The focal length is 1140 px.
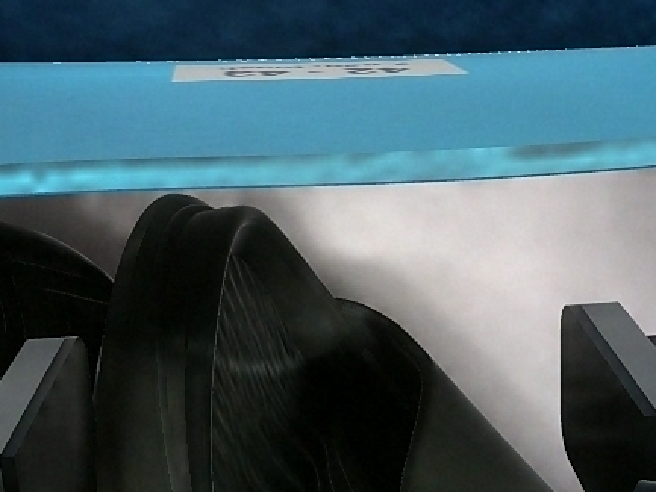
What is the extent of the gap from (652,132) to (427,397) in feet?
0.253

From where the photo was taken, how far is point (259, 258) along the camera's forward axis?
0.207 metres

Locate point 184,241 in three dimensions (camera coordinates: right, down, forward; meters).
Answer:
(-0.023, -0.001, 0.181)

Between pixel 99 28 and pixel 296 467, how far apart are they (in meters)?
0.095

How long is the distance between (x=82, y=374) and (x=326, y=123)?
4.6cm

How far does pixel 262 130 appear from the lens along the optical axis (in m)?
0.147

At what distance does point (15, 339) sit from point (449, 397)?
7.7 centimetres

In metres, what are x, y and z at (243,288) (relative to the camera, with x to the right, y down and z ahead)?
(-0.015, 0.008, 0.202)

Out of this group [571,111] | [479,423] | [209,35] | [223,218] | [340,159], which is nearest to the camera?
[340,159]

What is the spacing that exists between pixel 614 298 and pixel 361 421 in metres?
0.062

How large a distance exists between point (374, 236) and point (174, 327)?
0.261ft

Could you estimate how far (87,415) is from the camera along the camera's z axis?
5.93 inches

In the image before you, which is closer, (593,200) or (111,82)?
(111,82)

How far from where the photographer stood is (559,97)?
6.72 inches

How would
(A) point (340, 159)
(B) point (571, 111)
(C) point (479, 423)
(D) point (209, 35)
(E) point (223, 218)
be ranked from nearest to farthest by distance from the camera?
1. (A) point (340, 159)
2. (B) point (571, 111)
3. (E) point (223, 218)
4. (C) point (479, 423)
5. (D) point (209, 35)

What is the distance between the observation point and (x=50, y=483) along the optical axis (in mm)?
130

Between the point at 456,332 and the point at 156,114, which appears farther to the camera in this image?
the point at 456,332

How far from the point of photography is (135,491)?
15.2 centimetres

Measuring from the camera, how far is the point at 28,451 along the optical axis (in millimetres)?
121

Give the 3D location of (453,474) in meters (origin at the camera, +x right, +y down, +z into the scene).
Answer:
(0.021, 0.038, 0.191)

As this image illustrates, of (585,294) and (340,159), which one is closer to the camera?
(340,159)

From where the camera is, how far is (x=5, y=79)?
0.199 m

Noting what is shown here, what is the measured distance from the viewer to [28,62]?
8.74 inches
